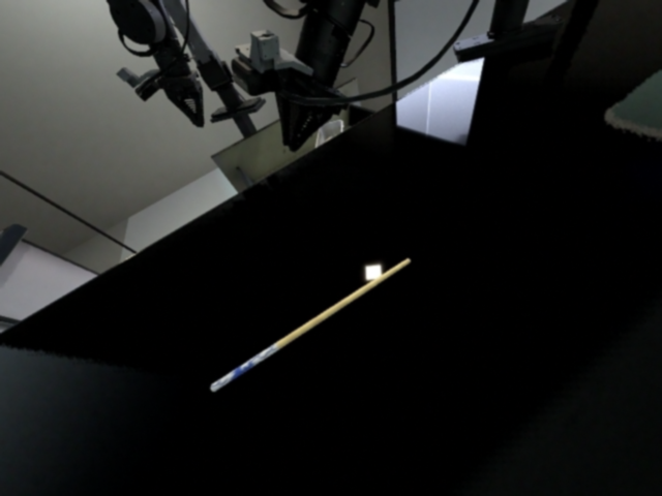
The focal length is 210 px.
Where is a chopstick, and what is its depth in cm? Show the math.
Location: (390, 273)
Endpoints: (211, 389), (409, 260)
Apparent size = √((409 - 211)² + (389 - 260)²) = 236 px
Real size ≈ 24.2 cm
Distance from the camera = focal length · real size / apparent size = 210 · 24.2 / 236 = 21.5 cm
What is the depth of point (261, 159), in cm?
82.1
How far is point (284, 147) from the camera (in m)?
0.84
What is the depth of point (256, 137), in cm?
76.8
